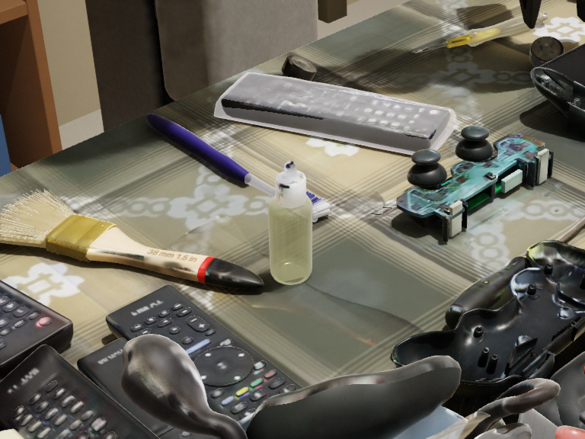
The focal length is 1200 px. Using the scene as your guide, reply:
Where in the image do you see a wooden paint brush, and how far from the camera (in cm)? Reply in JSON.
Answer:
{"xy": [77, 241], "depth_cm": 76.3}

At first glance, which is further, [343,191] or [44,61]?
[44,61]

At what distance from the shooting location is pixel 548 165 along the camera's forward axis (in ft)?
2.716

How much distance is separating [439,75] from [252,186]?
0.701ft

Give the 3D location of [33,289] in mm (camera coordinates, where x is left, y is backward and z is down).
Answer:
(162, -746, 44)

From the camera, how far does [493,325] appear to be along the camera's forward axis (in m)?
0.661

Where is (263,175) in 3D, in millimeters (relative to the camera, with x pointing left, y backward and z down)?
(20, -847, -31)

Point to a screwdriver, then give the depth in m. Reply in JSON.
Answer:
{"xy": [472, 35], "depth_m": 0.992}

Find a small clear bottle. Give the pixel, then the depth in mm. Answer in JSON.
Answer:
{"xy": [298, 251], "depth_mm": 724}

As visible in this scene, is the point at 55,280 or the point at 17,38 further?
the point at 17,38

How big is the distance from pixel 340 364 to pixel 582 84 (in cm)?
34.8

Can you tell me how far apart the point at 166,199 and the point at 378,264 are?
0.164 m

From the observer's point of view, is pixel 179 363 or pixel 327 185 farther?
pixel 327 185

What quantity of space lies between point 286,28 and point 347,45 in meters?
0.223

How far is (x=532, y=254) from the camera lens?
734mm

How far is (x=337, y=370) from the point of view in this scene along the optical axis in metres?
0.674

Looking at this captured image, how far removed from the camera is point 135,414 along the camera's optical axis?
2.049ft

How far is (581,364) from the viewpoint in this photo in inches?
23.77

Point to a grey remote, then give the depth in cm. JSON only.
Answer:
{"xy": [417, 130], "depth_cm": 85.3}

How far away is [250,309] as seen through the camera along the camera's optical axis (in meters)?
0.723

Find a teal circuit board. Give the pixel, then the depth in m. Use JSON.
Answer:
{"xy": [423, 202], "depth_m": 0.780}

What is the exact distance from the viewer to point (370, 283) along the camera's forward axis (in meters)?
0.739
